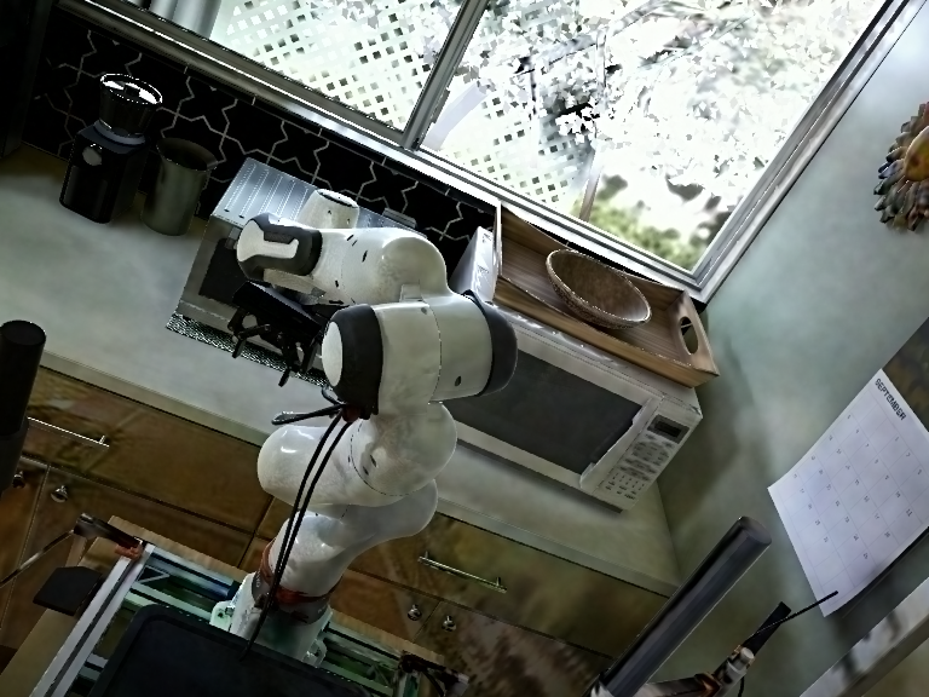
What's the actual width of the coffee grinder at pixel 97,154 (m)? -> 0.16
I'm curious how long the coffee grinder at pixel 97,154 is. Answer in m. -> 0.31
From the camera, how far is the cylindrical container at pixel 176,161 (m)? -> 1.95
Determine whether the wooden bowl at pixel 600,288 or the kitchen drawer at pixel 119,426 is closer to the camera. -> kitchen drawer
